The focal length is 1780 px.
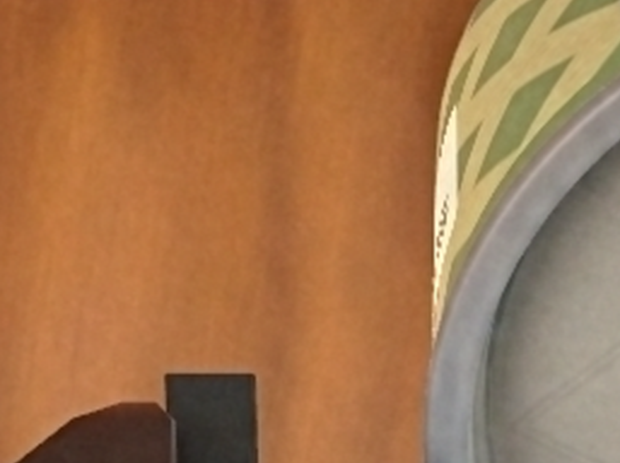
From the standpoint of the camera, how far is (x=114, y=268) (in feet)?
0.583

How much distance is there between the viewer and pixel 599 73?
115 millimetres

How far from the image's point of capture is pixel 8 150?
0.570 ft

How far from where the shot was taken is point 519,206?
11.2 cm

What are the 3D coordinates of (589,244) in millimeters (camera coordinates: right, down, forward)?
(19, 1, 121)

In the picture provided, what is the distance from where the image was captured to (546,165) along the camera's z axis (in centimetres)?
11.1

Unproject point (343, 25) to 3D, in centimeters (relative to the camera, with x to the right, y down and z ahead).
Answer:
(0.3, -1.9, 16.6)

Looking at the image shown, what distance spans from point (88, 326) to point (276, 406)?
0.81 inches

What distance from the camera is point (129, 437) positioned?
100 mm

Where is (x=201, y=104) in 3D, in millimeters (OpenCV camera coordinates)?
(-10, -12, 170)

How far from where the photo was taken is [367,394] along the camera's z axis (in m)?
0.181

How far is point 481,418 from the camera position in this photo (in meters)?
0.125

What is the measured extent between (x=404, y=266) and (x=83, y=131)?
34mm

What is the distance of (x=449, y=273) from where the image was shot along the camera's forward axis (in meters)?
0.124

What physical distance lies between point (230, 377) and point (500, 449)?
2.7cm
